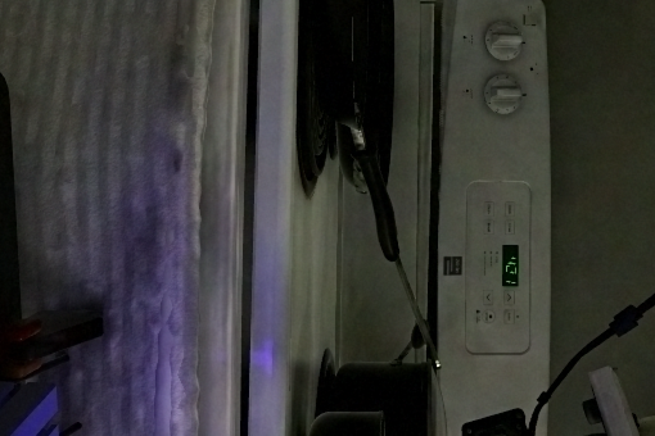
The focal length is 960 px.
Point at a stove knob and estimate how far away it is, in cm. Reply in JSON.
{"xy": [510, 45], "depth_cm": 130.2}
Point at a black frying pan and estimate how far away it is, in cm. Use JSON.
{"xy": [347, 101], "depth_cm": 87.3}
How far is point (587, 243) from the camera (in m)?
1.405
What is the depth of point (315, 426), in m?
0.838
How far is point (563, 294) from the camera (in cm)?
140.3
